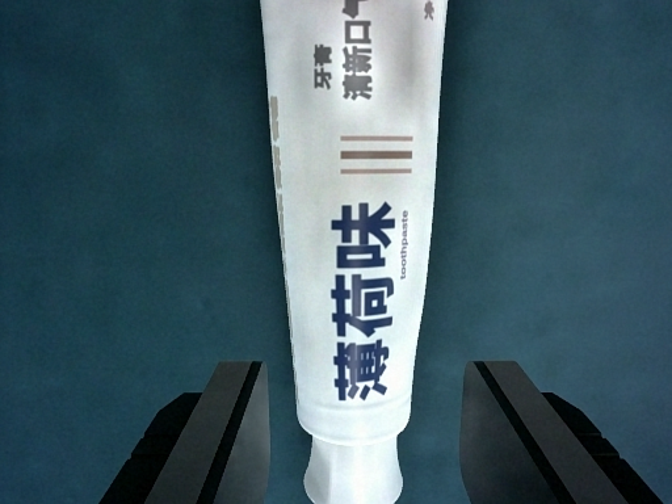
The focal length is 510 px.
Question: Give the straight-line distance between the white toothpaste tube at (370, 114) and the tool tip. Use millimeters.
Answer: Approximately 80 millimeters

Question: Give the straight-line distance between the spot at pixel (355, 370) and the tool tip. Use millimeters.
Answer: Approximately 58 millimeters

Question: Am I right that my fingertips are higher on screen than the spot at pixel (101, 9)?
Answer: No

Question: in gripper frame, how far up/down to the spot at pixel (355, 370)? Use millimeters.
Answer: 18 millimeters down

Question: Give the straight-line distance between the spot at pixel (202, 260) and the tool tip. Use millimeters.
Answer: Approximately 99 millimeters

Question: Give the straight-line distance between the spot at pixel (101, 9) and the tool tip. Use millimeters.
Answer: Approximately 136 millimeters

